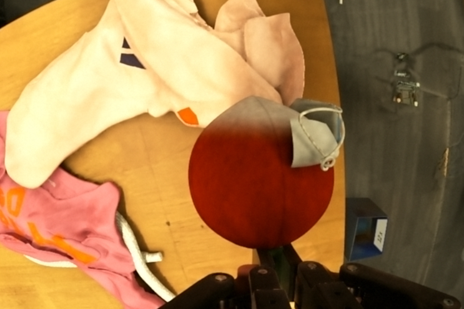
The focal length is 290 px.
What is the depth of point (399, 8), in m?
0.954
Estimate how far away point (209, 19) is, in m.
0.263
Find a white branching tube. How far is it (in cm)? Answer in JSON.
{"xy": [148, 276], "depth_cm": 35.5}
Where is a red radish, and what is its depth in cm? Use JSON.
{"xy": [273, 184], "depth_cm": 11.5}
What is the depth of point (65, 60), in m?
0.244
